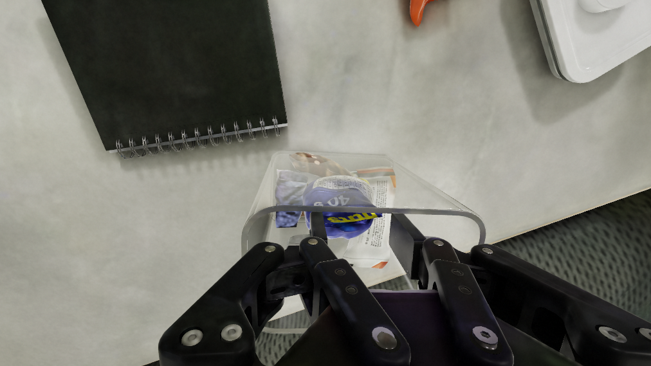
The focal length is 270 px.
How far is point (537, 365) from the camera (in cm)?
6.7
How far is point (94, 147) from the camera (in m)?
0.286
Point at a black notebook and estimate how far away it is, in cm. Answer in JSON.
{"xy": [222, 78], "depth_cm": 25.2}
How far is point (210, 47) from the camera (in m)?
0.242
